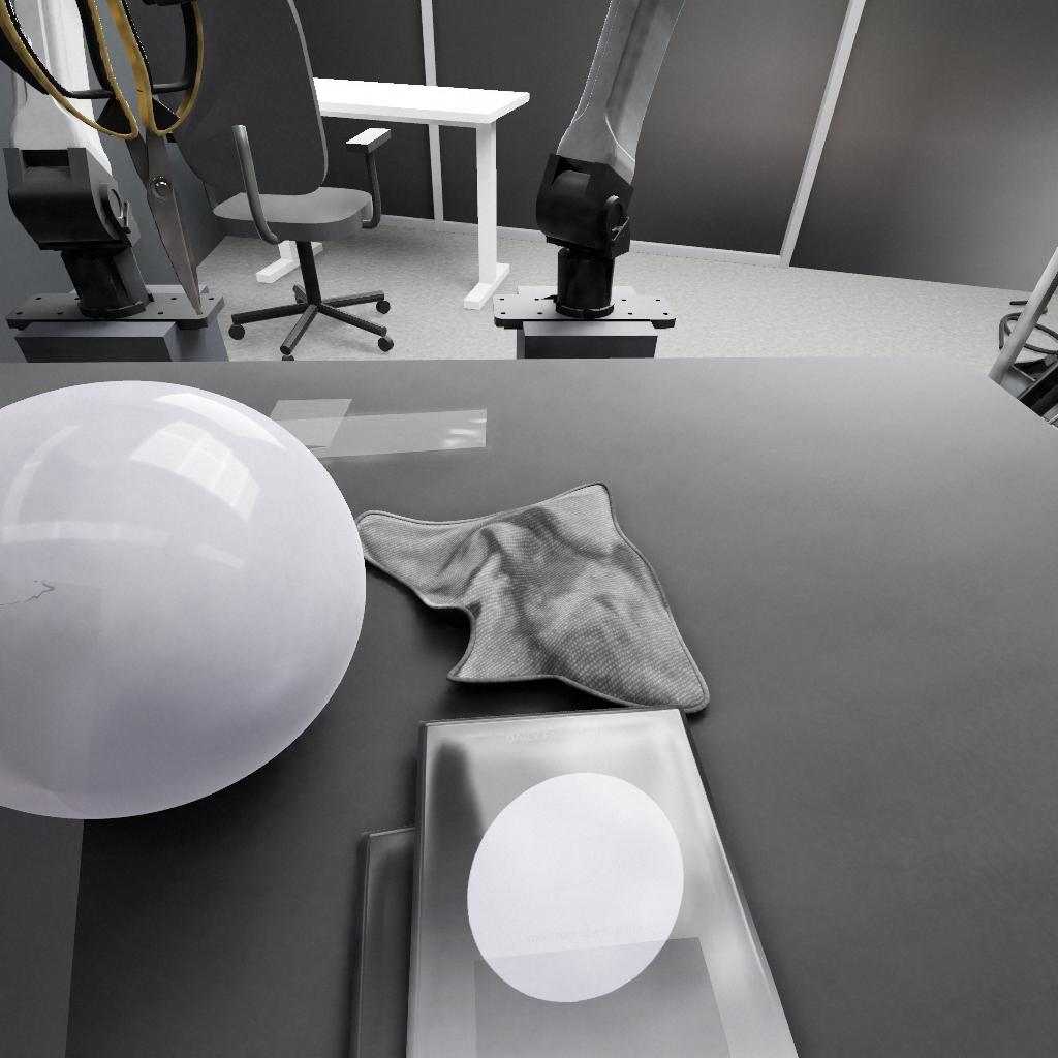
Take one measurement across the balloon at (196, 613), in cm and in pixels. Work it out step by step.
Real size ≈ 14.9 cm
Edges: (107, 382), (257, 768)
Apparent size = √((257 − 107)² + (768 − 382)²) = 414 px
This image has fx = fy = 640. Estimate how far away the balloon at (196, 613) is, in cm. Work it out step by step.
Depth = focal length × real size ÷ apparent size = 640 × 14.9 ÷ 414 = 23.0 cm
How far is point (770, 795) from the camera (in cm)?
29.0
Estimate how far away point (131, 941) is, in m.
0.240
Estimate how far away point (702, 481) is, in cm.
47.1
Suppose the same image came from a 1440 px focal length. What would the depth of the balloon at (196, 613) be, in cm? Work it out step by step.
Depth = focal length × real size ÷ apparent size = 1440 × 14.9 ÷ 414 = 51.8 cm
